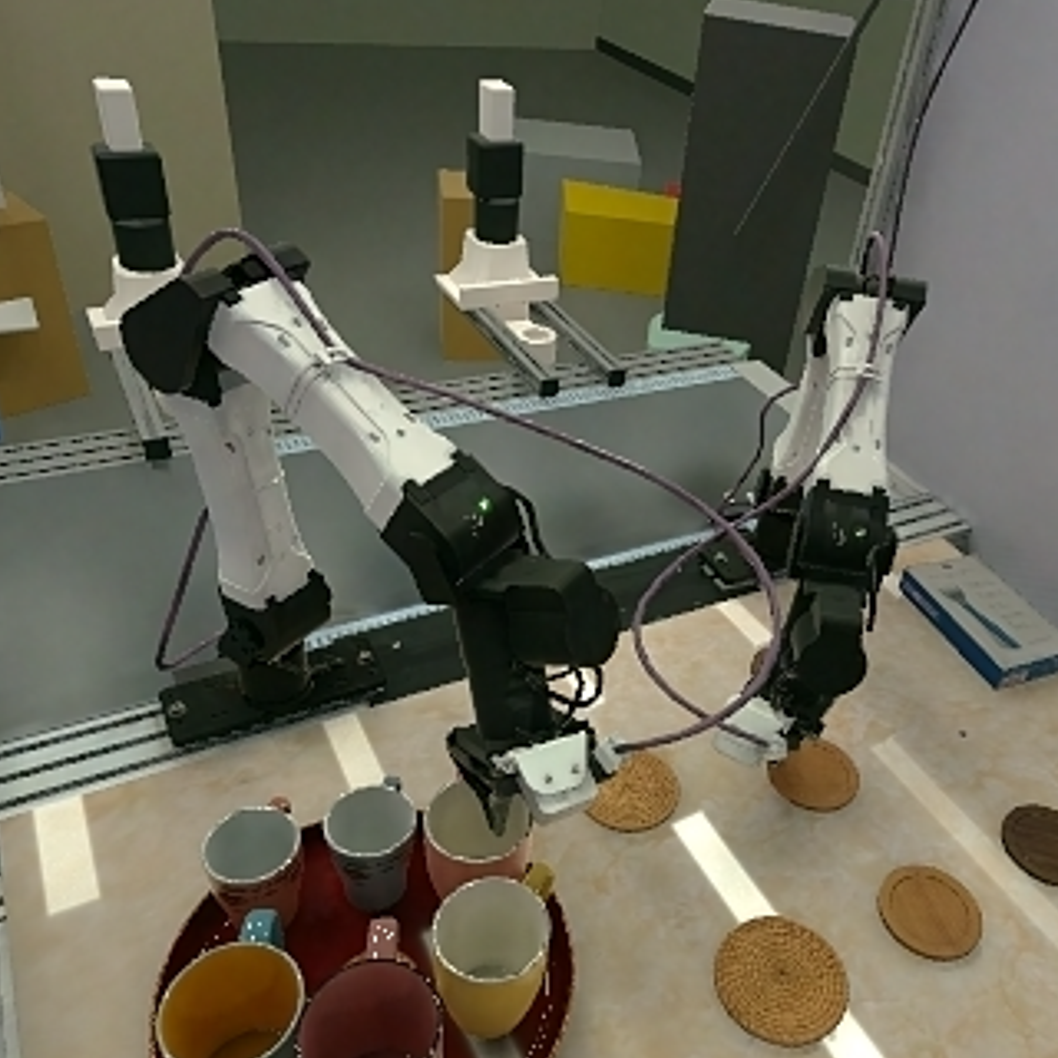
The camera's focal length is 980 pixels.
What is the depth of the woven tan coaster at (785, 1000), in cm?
77.4
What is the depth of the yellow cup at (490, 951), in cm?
68.2
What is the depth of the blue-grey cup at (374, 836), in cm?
80.2
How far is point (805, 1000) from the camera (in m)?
0.777
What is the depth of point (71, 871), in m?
0.792
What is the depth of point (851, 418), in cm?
83.1
